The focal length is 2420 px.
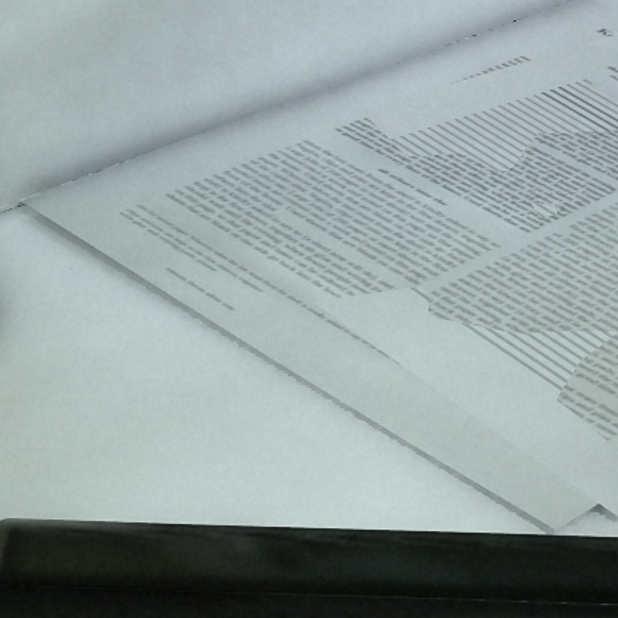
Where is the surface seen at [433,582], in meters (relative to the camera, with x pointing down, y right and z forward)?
(0.060, 0.027, 0.532)

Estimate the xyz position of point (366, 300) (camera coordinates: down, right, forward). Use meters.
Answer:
(-0.003, 0.017, 0.726)

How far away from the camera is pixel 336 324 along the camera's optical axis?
0.71m

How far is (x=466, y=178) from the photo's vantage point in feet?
2.62

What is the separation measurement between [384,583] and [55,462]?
142mm

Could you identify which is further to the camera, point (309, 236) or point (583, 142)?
point (583, 142)

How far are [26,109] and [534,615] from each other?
28.6 cm

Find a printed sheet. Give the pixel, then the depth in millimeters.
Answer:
[507,401], 686 millimeters

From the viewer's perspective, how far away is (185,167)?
30.87 inches

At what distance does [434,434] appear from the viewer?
669mm

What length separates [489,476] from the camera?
65.3 centimetres

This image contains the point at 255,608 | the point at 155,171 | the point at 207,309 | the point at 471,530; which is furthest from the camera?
the point at 155,171

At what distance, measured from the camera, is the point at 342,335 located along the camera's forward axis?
0.71 m

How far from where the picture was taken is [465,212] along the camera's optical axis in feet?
2.55

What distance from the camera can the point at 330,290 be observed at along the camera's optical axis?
28.70 inches

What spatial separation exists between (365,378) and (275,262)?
0.215 ft

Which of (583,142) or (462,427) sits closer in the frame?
(462,427)

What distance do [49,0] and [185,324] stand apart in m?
0.11
